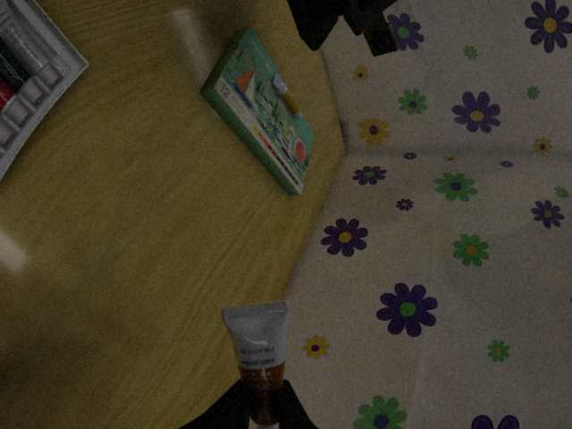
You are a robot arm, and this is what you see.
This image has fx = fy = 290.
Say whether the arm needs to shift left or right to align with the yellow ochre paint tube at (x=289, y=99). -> right
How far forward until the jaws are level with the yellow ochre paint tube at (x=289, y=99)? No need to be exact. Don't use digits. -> nine inches
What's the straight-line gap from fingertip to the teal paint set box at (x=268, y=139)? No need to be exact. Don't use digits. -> nine inches
